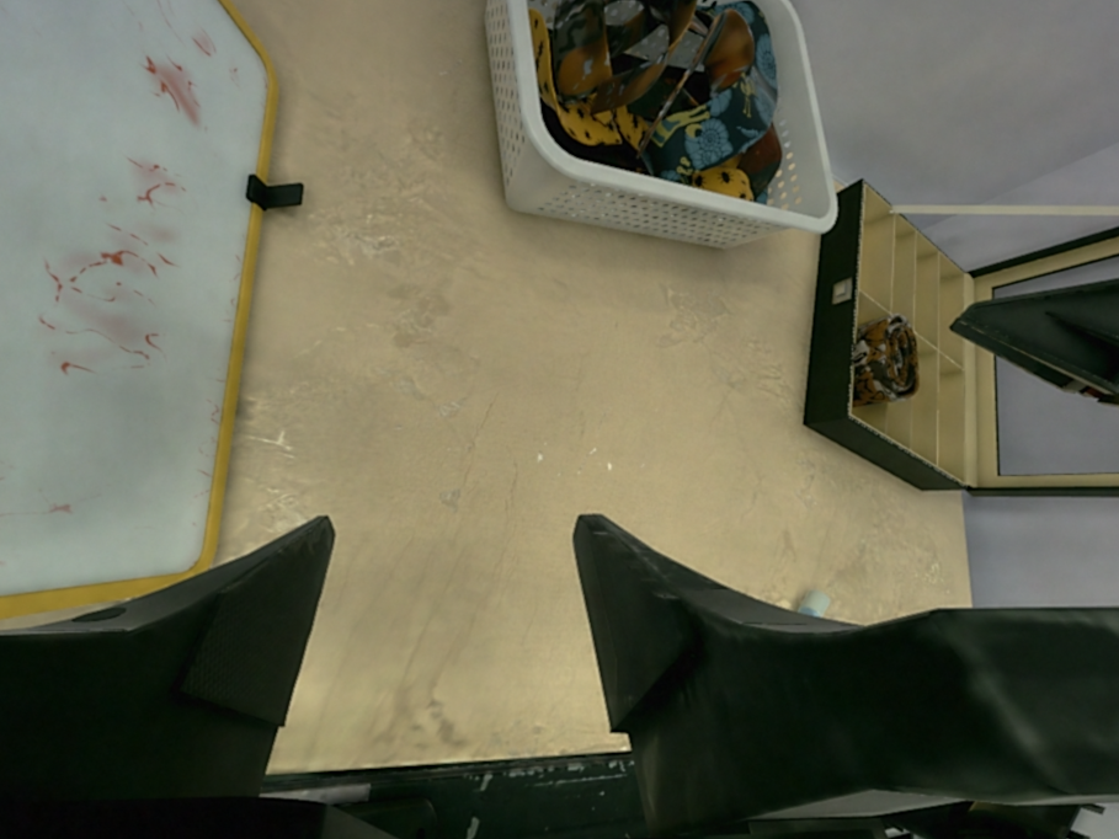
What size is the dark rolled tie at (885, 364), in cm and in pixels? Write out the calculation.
True size ≈ 9.5 cm
Endpoints: (885, 317), (885, 403)
Size in pixels = 403 − 317 = 86 px
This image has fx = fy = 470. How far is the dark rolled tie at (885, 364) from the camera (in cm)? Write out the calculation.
Distance = focal length × true size / size in pixels = 470 × 9.5 / 86 = 51.9 cm
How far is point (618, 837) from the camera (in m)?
0.37
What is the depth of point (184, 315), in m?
0.27
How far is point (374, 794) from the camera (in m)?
0.30
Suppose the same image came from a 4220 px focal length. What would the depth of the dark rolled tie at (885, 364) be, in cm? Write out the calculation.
Distance = focal length × true size / size in pixels = 4220 × 9.5 / 86 = 466.2 cm
